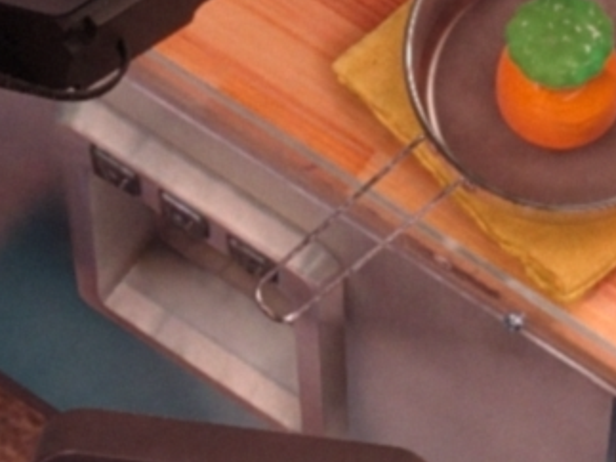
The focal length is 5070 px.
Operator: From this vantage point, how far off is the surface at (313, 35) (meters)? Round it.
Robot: 1.5 m.
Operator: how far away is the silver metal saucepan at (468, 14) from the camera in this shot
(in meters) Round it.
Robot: 1.5 m.
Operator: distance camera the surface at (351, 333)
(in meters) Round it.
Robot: 1.7 m.
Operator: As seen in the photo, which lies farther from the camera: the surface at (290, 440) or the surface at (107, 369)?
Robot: The surface at (107, 369).
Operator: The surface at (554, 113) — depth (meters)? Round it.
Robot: 1.5 m.
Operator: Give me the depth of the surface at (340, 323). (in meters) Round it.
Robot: 1.7 m.
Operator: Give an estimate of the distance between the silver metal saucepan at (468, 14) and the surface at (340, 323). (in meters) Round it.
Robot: 0.2 m.
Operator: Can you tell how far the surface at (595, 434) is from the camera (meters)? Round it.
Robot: 1.6 m.
